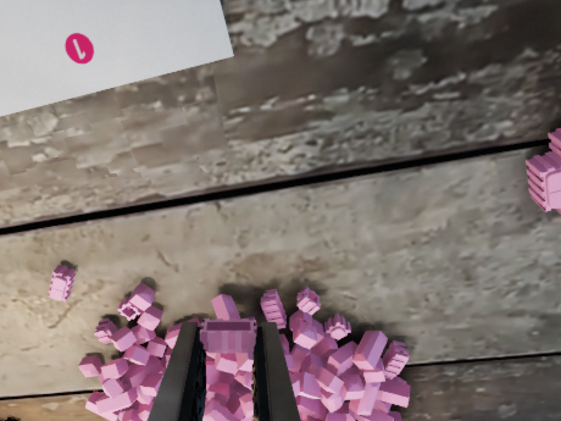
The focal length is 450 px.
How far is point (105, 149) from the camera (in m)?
0.163
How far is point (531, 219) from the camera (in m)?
0.159
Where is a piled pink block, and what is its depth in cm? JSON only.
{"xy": [135, 353], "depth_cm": 19.2}
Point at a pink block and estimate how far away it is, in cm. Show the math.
Location: (273, 306)
Opposite edges: (265, 290), (280, 328)
Size in the image = sqrt((280 - 265)^2 + (328 - 290)^2) = 41 px
True size ≈ 1.7 cm
Depth = focal length * true size / size in the image = 450 * 1.7 / 41 = 18.7 cm
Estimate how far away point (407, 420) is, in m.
0.218
